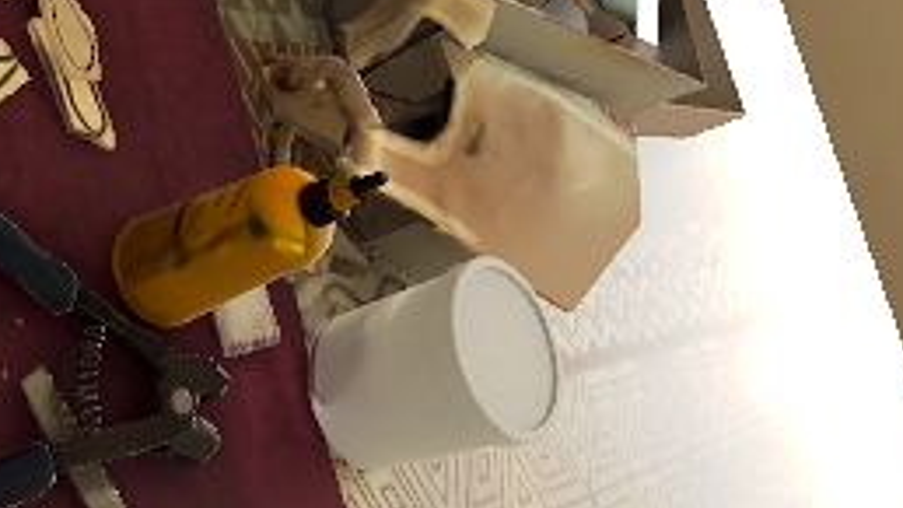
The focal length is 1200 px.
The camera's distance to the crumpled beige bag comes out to 598 mm.
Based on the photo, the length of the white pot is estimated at 118 mm.
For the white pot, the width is 76 mm.
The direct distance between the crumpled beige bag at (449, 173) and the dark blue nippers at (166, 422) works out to 205 mm.
